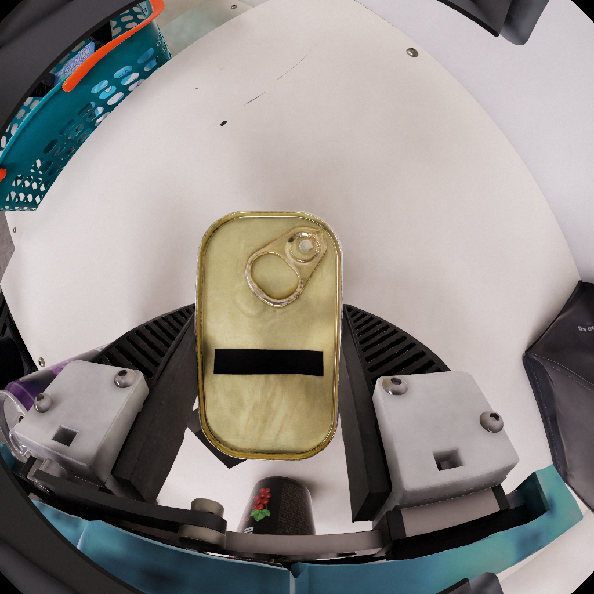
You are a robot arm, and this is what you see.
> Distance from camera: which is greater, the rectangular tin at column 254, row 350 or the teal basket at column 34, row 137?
the teal basket
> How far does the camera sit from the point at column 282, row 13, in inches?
approx. 7.6in
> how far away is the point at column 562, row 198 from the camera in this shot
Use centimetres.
approx. 17.5cm
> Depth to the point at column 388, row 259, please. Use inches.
approx. 8.5in
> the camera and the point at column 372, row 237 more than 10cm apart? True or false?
true
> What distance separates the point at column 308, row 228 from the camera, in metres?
approx. 0.105m
